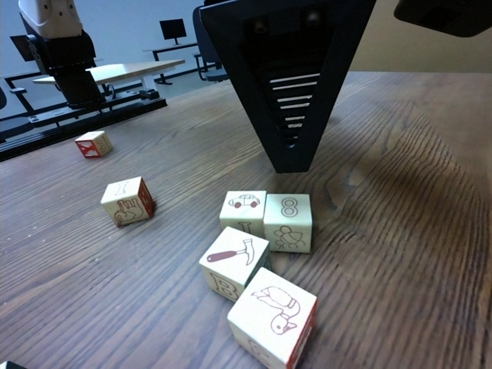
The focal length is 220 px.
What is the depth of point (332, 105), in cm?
9.7
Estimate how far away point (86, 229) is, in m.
0.201
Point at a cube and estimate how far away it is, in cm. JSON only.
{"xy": [293, 228], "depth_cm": 13.7}
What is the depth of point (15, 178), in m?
0.310
